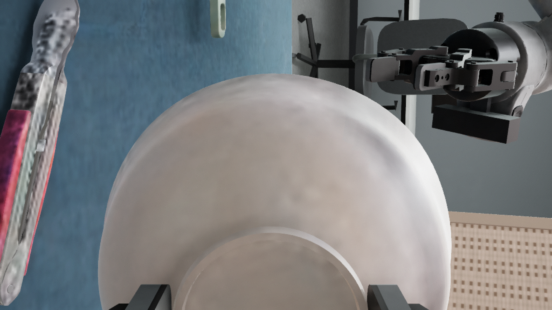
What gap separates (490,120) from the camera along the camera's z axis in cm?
62.5

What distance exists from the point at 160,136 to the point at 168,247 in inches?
1.55

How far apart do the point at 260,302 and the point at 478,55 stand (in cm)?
51.0

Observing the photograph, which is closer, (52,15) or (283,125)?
(283,125)

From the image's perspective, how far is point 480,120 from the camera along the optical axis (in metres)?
0.634

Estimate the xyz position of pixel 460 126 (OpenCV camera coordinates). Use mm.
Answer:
(204, -31, 652)

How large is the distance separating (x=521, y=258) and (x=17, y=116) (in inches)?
54.75

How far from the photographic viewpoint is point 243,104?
6.79 inches

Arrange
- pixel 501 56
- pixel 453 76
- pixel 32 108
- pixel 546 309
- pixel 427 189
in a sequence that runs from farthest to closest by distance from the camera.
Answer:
1. pixel 546 309
2. pixel 501 56
3. pixel 453 76
4. pixel 32 108
5. pixel 427 189

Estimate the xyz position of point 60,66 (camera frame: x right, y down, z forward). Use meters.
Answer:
(-0.148, -0.061, 0.406)

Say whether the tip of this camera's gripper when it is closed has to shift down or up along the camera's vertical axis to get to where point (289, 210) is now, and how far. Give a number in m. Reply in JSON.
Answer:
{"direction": "up", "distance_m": 0.029}

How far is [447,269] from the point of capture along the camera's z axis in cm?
17.5

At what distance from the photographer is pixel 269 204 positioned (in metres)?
0.150

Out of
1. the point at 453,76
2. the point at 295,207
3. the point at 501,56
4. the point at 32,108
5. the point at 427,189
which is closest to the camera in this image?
the point at 295,207

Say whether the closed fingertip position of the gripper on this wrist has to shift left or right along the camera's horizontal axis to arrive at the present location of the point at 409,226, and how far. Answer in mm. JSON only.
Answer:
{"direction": "right", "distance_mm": 38}

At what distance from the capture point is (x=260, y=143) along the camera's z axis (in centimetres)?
15.8

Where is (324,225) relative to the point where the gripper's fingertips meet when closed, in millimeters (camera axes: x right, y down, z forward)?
(14, -25, 3)

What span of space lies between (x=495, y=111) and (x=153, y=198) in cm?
56.2

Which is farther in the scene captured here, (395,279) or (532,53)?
(532,53)

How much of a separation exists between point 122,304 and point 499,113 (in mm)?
578

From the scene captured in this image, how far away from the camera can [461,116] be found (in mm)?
650

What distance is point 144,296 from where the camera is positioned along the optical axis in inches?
5.43

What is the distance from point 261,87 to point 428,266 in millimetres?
74

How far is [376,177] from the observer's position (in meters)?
0.160

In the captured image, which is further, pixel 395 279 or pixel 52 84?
pixel 52 84

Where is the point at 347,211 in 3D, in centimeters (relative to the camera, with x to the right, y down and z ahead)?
(1.9, 1.5, 15.2)

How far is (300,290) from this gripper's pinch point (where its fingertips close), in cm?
1.2
